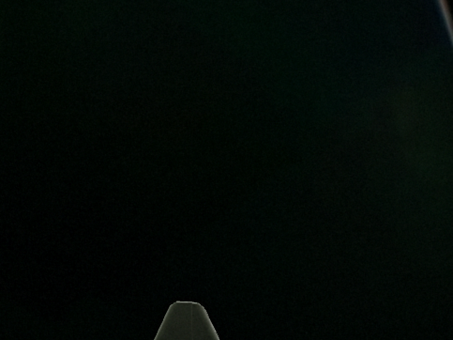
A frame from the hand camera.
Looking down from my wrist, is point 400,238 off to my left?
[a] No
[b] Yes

a

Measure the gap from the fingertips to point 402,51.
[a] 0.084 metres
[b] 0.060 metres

a

